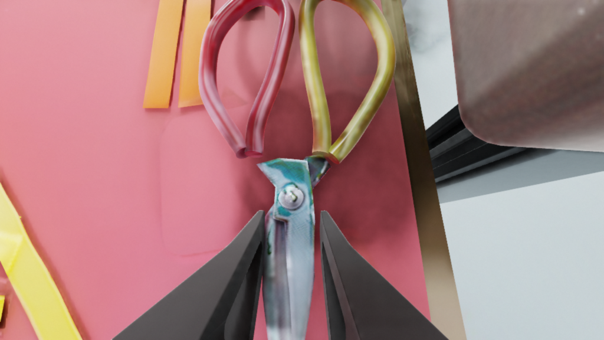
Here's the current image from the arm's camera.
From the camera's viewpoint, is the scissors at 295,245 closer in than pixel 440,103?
yes

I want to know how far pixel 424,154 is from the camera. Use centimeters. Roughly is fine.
16 cm

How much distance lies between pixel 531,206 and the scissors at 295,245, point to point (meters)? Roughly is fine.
1.14 m

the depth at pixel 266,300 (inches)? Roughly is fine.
4 in

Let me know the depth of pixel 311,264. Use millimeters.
112 mm

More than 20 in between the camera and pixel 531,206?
yes

